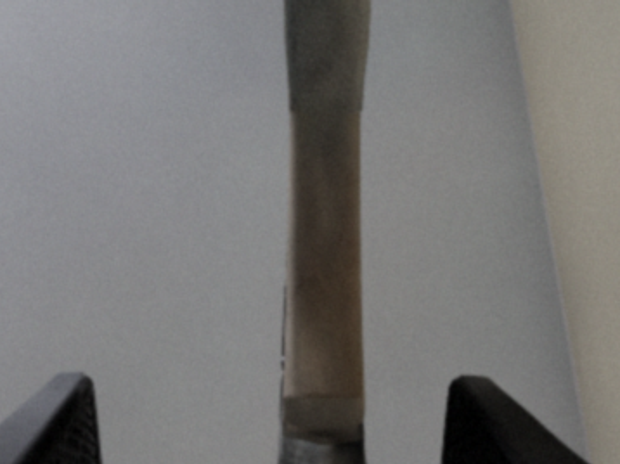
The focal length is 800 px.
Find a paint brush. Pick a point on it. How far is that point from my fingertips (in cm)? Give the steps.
Where the fingertips would meet: at (272, 424), depth: about 12.6 cm
Paint brush: at (317, 298), depth: about 11.0 cm
Forward = object depth - fingertip depth = 11.0 - 12.6 = -1.6 cm
Right of the fingertips: about 0.6 cm
Down from the fingertips: about -2.0 cm
Total distance = sqrt(forward^2 + right^2 + down^2) = sqrt((-1.6)^2 + 0.6^2 + (-2.0)^2) = 2.6 cm
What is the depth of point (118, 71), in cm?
68.7
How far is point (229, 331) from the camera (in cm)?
56.3
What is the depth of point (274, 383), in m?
0.543
